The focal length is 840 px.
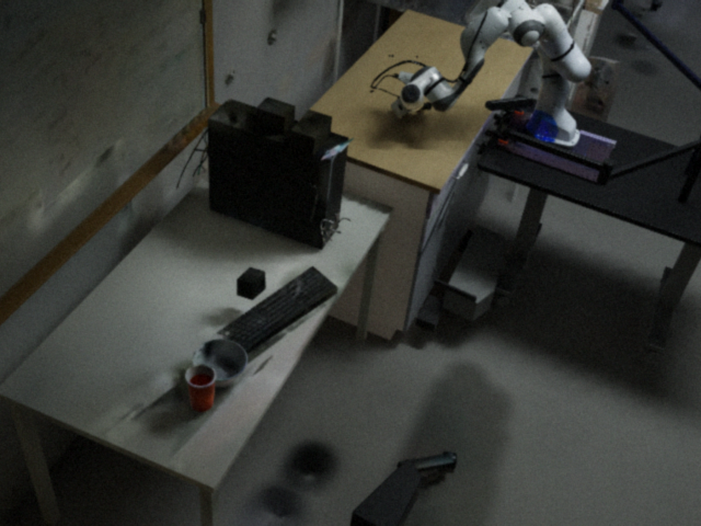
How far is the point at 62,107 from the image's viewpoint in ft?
8.027

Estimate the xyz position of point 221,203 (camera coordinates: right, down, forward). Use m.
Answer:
(-0.470, -0.218, 3.085)

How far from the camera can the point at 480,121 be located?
344.6 centimetres

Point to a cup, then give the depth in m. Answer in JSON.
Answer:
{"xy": [206, 375], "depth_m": 2.461}

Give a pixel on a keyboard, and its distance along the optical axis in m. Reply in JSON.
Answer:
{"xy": [314, 292], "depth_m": 2.835}

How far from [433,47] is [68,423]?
92.77 inches

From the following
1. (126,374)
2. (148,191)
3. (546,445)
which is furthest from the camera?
(546,445)

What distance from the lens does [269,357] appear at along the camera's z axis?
2.647 m

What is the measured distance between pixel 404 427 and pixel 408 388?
205 mm

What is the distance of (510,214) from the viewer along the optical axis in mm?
4483

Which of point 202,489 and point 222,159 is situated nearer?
point 202,489

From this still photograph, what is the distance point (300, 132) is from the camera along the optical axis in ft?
8.927

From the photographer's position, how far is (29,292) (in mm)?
2505

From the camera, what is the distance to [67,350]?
8.518 ft

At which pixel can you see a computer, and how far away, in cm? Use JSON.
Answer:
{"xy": [256, 181], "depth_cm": 294.6}

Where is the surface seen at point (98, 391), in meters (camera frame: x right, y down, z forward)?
(-0.741, 0.378, 2.494)

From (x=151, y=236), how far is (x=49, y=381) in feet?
2.268

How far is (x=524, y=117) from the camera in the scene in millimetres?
3631

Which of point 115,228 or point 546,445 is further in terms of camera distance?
point 546,445

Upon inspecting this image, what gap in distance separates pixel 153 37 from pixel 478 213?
2.202 meters
